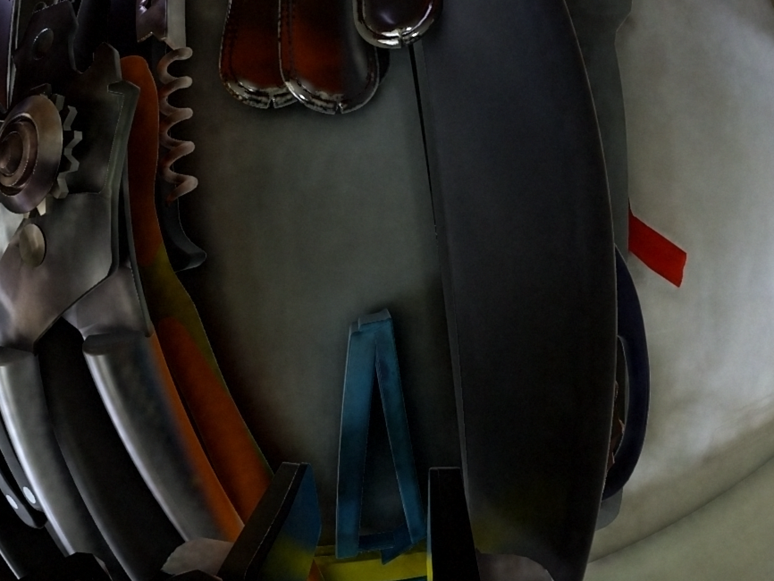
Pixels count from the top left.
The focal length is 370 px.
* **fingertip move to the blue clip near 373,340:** 0.1 centimetres to the right, then 3.7 centimetres up, then 0.7 centimetres forward
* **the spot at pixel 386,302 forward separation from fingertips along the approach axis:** 1.8 centimetres
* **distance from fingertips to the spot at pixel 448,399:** 3.3 centimetres
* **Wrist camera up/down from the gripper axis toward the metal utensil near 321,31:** up
